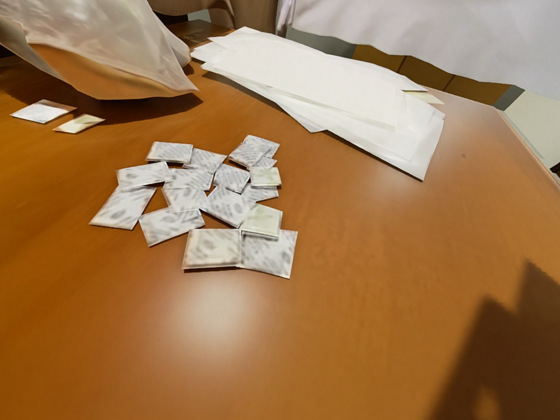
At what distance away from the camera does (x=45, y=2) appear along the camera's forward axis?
0.571 ft

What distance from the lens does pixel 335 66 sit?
0.399 metres

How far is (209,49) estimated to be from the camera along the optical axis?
1.246 ft

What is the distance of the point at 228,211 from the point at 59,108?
226mm

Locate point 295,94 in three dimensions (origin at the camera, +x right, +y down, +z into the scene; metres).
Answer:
(0.023, -0.174, 0.306)

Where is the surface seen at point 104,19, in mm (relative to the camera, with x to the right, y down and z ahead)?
(-165, -179, 191)

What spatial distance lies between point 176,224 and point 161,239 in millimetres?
14

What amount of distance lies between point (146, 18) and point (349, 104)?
26.8 cm

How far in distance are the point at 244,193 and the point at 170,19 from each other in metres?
0.629

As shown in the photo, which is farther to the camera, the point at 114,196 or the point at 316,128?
the point at 316,128

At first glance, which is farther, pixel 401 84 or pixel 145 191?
pixel 401 84

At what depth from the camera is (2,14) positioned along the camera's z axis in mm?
165

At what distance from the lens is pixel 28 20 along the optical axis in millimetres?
167

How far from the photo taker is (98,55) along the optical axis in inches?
7.25

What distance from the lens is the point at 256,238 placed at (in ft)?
0.507

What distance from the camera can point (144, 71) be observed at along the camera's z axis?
210mm

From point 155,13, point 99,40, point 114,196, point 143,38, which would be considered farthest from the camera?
point 155,13
